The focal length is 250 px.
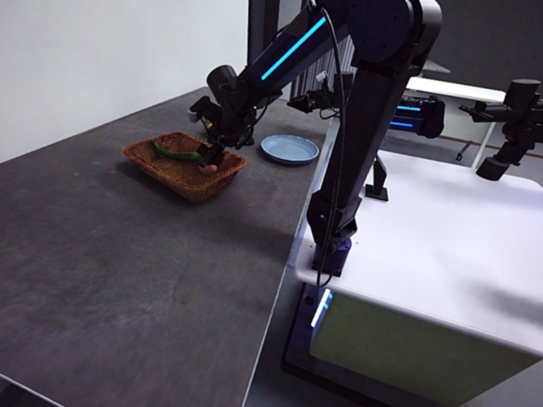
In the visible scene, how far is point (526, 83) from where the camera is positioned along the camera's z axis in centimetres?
67.8

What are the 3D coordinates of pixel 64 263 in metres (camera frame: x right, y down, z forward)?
(-0.362, 0.105, 0.436)

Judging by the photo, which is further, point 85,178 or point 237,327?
point 85,178

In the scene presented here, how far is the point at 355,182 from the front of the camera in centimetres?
35.4

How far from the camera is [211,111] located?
527mm

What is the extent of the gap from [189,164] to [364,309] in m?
0.635

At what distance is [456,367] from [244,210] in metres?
0.740

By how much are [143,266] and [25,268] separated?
0.187 m

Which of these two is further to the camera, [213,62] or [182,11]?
[213,62]

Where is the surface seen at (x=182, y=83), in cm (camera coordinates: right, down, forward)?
(-45.3, -60.7, 126.3)

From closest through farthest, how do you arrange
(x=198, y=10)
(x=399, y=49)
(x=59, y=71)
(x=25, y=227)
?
1. (x=399, y=49)
2. (x=25, y=227)
3. (x=59, y=71)
4. (x=198, y=10)

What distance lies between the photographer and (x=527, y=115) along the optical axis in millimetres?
718

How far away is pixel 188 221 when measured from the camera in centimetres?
55.1

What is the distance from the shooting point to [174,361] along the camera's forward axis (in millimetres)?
336

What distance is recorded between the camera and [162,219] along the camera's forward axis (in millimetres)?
548

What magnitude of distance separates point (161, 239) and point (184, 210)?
0.095m

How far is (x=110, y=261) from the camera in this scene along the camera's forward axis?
448 mm
